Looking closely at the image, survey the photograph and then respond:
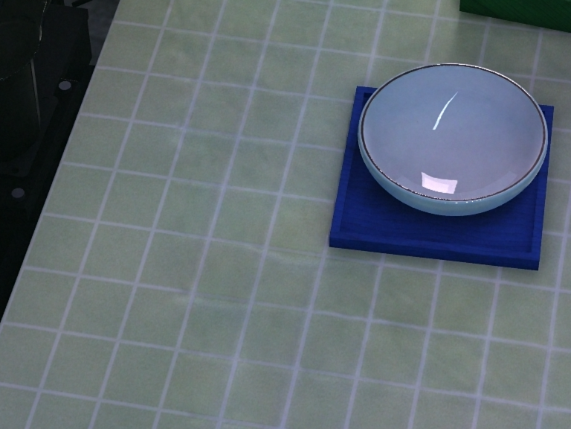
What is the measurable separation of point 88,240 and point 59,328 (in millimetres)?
75

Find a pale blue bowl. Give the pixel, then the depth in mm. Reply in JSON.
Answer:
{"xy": [463, 158], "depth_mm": 1353}

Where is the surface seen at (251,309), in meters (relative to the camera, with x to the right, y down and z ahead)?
(-0.022, 0.062, 1.288)

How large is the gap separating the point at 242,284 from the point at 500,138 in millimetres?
210

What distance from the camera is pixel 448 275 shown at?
1.303 m

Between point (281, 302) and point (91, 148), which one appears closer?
point (281, 302)

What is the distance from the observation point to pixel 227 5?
1.468 meters

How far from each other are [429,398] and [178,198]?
9.22 inches

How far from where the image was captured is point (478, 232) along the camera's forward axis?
131.9cm

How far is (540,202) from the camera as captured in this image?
132.8 centimetres

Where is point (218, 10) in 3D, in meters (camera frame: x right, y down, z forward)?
(-0.050, -0.152, 1.465)

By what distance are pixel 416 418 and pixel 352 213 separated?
0.547ft

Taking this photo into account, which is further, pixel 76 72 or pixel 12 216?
pixel 76 72

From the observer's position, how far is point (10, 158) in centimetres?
137.0

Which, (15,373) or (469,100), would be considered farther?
(469,100)

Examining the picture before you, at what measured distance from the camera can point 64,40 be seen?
1.449m

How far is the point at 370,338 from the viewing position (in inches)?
50.05

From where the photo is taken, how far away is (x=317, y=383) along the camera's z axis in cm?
124.9
